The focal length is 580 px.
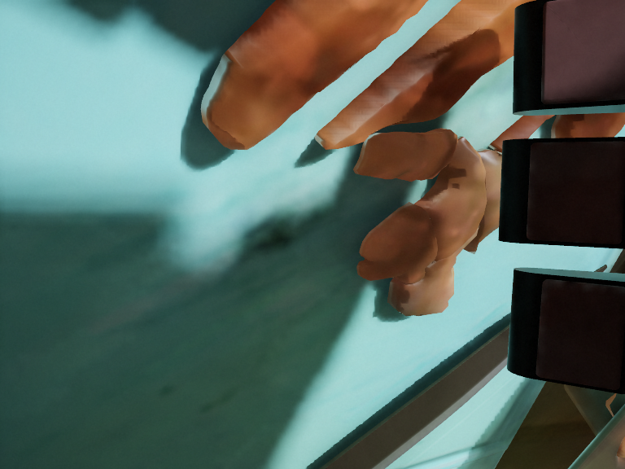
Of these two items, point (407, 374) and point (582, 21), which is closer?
point (582, 21)

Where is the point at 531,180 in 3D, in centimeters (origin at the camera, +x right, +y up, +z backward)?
(5.3, 1.3, -14.1)

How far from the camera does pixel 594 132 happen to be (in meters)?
0.209

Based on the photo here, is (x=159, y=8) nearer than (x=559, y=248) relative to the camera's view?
Yes

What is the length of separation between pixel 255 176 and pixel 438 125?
0.065 meters

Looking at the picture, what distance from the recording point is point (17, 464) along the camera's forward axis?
19.1 cm

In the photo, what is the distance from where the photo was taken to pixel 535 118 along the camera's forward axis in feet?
0.665

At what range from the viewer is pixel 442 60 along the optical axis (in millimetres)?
157

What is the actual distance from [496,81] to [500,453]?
26.6cm

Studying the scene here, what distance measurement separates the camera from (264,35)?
0.137 metres

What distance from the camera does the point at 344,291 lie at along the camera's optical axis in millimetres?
217

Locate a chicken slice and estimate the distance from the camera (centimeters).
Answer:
[312, 50], 13.4 centimeters

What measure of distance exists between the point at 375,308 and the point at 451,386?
71 millimetres

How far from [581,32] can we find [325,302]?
123 mm

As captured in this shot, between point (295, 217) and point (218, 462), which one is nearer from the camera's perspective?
point (295, 217)

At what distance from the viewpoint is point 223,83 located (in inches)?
5.52

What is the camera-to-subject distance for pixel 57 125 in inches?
5.43

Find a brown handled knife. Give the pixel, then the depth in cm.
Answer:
(374, 456), 27.7 cm

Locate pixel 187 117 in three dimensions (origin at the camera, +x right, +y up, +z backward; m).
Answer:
(-0.032, 0.030, -0.151)
